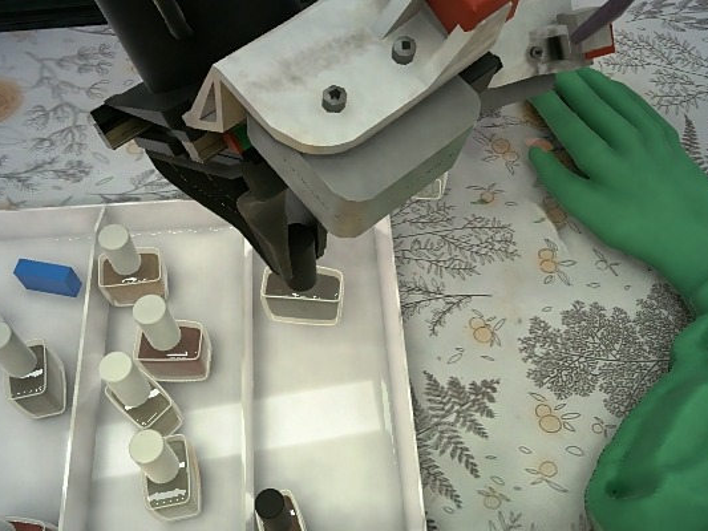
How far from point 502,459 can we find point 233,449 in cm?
13.8

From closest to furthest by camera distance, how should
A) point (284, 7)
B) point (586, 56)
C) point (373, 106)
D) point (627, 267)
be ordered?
point (373, 106) → point (284, 7) → point (586, 56) → point (627, 267)

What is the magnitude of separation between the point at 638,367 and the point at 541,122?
0.579ft

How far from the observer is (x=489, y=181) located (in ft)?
1.52

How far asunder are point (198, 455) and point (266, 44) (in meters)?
0.27

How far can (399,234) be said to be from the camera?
44.5 cm

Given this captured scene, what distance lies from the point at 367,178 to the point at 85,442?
0.27m

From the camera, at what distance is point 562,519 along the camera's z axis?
0.36 metres

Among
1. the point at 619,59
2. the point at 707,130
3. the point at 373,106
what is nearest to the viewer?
the point at 373,106

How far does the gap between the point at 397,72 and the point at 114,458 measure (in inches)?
11.26

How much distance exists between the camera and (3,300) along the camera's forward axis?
0.42 metres

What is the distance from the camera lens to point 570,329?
41.3 cm

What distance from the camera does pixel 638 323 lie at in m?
0.41

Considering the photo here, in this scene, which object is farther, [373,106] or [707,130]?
[707,130]

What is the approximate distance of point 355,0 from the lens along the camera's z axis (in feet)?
0.55

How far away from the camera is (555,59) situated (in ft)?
1.07

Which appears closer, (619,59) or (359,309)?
(359,309)

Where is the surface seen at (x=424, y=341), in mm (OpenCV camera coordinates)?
(39, 42, 410)

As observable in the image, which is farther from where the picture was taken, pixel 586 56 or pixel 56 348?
pixel 56 348

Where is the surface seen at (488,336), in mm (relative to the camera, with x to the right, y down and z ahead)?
(75, 40, 412)

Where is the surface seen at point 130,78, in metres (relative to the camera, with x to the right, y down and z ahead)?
(-0.151, -0.127, 0.508)

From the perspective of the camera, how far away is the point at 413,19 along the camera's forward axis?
16.8cm

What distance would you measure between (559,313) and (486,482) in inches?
4.21
